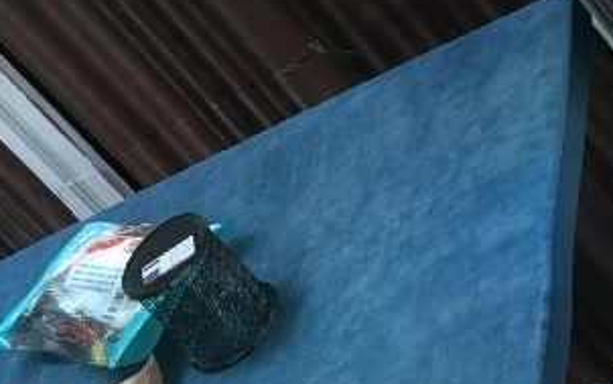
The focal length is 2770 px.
What distance separates the spot at (x=100, y=360) from the camera (metres)? Format: JSON
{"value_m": 2.21}

Find the depth of the black mesh pen holder near (x=189, y=230). Answer in metres. Format: JSON
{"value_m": 2.12}

Can you tell how far the spot at (x=500, y=181) is from the camera (metres)? Format: JSON
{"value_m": 2.07}

Camera distance of the spot at (x=344, y=265) (metres)? Format: JSON
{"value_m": 2.13}

